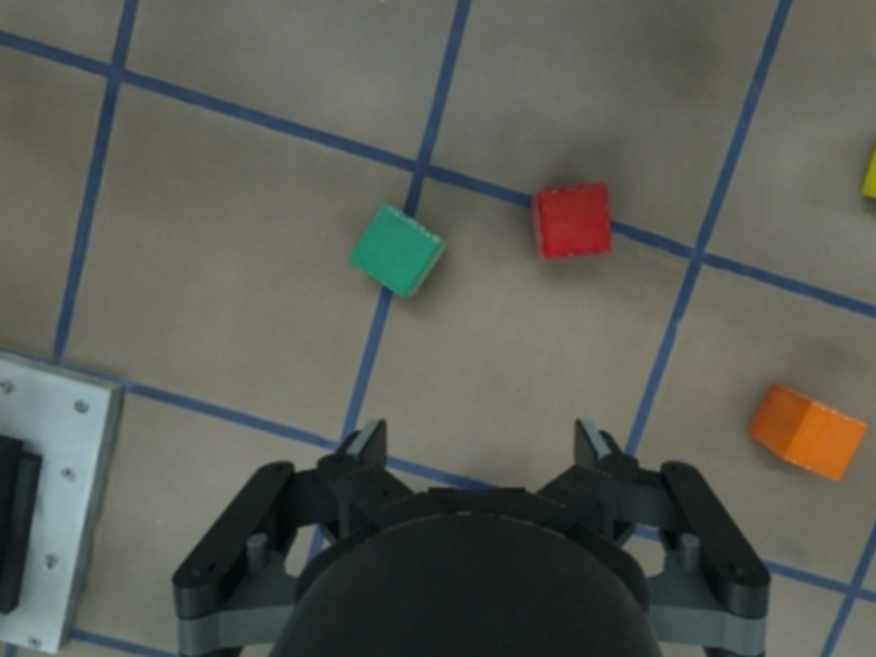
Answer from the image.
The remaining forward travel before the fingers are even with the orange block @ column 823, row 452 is 122 mm.
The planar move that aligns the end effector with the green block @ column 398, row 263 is 60 mm left and 77 mm up.
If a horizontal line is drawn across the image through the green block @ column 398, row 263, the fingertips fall below it.
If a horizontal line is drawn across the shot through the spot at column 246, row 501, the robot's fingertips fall above it.
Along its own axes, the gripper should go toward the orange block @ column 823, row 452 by 257 mm right and 66 mm down.
